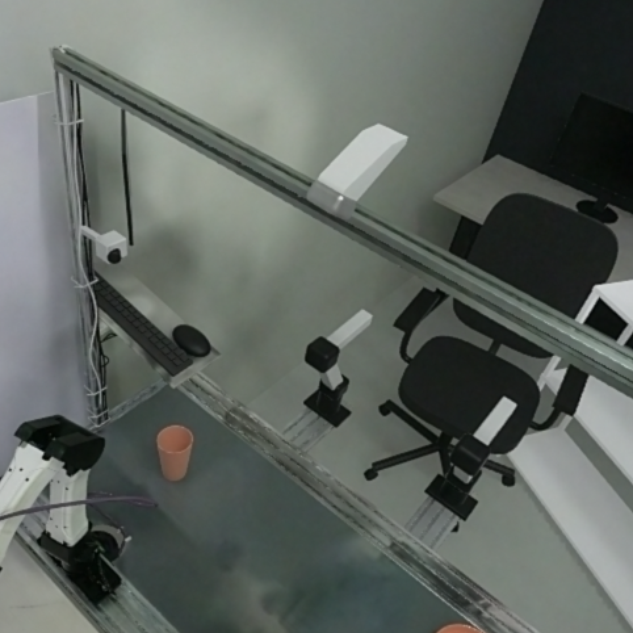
Q1. Tell me the distance from the viewpoint to the mouse @ <192, 347>. Measure in cm. Digits only.
A1. 133

Q2. what depth is the pink tumbler @ <177, 448> at
Measure in cm. Digits only.
A2. 144

Q3. Find the real distance, not the image one, between the surface at <50, 252> and the mouse @ <192, 347>. Measure in cm. Digits only.
A3. 35

